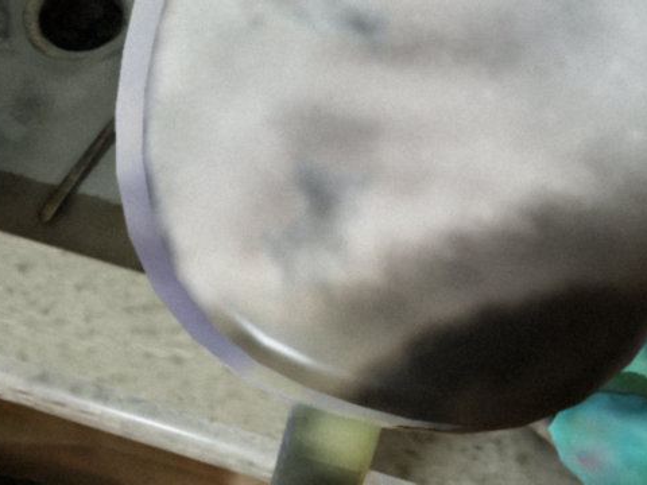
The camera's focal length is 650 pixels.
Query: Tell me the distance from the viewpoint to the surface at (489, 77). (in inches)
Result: 5.9
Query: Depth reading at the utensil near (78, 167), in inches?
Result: 22.8
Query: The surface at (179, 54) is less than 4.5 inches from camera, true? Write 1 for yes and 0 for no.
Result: 0
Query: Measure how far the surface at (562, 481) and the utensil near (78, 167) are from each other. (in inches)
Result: 17.9
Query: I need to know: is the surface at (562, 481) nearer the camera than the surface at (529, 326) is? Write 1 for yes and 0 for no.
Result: 0
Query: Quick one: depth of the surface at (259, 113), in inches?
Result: 5.8
